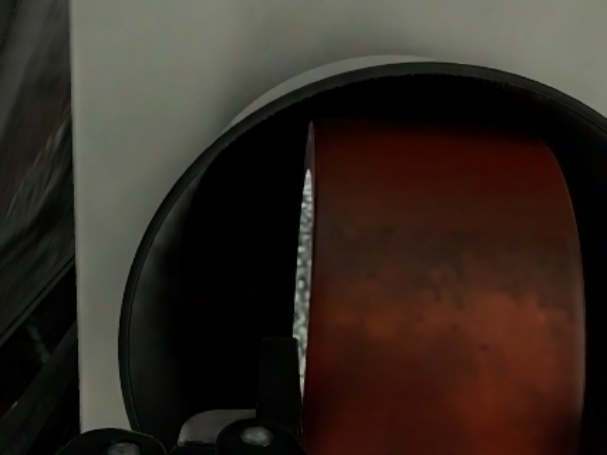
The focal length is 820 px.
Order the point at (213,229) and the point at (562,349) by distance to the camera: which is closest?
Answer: The point at (562,349)
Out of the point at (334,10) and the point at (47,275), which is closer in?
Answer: The point at (334,10)
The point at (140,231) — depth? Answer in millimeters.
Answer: 257 mm
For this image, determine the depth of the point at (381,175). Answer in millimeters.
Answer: 156 mm
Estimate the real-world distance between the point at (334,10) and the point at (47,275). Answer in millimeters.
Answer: 534 mm
